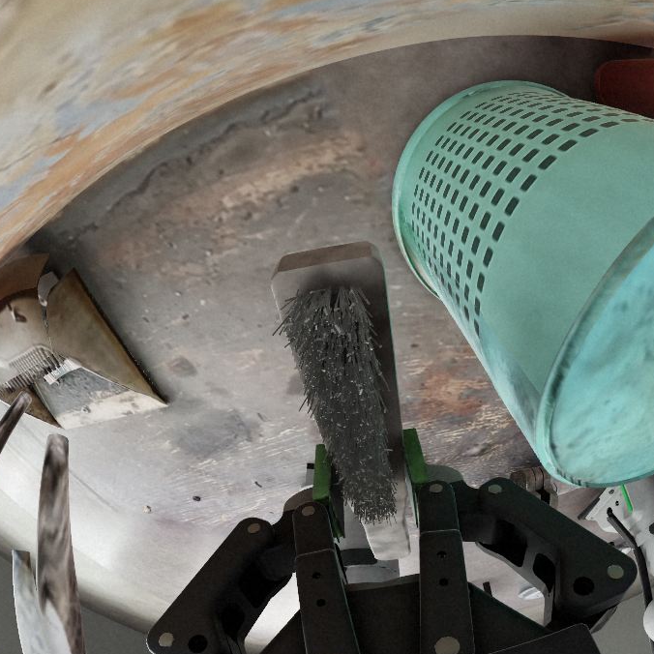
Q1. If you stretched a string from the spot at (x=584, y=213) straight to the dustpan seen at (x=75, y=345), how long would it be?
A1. My estimate is 44.0cm.

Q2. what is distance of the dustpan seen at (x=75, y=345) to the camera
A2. Estimated at 34.1cm.

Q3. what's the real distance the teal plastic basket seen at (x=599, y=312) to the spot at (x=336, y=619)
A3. Straight line: 11.6cm.

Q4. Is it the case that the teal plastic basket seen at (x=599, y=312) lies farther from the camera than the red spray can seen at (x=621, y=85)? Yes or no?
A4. no

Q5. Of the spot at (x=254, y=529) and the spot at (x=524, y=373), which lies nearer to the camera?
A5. Looks like the spot at (x=254, y=529).

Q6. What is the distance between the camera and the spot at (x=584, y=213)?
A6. Depth: 10.2cm.

